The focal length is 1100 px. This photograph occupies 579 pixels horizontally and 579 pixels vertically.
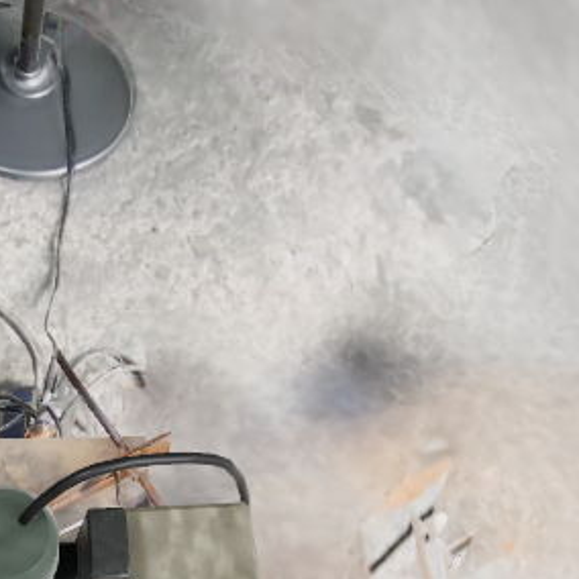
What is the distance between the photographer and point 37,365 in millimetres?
1875

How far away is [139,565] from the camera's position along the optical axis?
785 millimetres

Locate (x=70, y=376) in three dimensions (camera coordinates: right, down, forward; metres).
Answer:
(-0.256, 0.101, 1.269)

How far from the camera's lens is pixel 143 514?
80.4cm

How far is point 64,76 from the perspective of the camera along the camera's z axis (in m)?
2.153

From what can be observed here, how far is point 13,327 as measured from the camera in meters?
1.922

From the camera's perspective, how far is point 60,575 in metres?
0.765

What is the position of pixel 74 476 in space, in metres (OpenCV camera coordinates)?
(-0.132, 0.115, 0.670)

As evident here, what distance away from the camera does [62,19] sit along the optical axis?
2.269m

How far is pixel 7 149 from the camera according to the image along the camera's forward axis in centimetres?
207.7

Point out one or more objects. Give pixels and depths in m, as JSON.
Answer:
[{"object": "dark round base stand", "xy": [7, 109], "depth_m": 2.104}]
